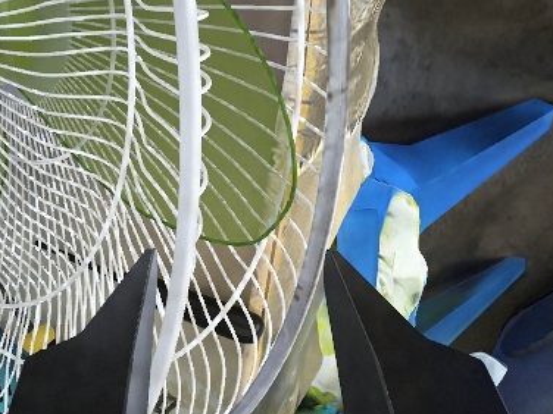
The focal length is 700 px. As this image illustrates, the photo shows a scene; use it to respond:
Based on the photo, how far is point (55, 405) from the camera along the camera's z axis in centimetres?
7.0

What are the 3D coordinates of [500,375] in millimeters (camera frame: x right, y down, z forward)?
(161, 122, 519)

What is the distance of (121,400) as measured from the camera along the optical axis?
0.071 m

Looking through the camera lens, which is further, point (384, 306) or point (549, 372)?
point (549, 372)

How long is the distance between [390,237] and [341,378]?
0.480 meters

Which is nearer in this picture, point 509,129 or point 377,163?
point 377,163

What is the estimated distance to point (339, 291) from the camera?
0.331 feet

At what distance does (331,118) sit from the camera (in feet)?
0.550

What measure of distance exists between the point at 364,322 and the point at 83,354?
3.4 centimetres

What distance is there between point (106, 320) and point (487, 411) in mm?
44

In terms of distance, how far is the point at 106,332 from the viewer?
0.082 meters

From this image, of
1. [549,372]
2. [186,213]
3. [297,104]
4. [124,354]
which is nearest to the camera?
[124,354]

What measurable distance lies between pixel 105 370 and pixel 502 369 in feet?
1.625

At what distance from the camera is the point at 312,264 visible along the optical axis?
0.185 m

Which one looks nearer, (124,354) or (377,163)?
(124,354)

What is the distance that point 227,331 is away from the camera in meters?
0.330

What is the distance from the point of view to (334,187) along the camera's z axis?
0.571 feet

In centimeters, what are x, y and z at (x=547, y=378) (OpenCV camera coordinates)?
(31.6, 20.1, 84.5)

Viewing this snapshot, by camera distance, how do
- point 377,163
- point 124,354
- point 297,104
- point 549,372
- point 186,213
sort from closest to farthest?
1. point 124,354
2. point 186,213
3. point 297,104
4. point 377,163
5. point 549,372

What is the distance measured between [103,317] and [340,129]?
96mm

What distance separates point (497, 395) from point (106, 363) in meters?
0.042

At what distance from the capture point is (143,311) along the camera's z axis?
89 millimetres

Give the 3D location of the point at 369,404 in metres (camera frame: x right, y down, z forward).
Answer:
(0.011, 0.023, 0.081)
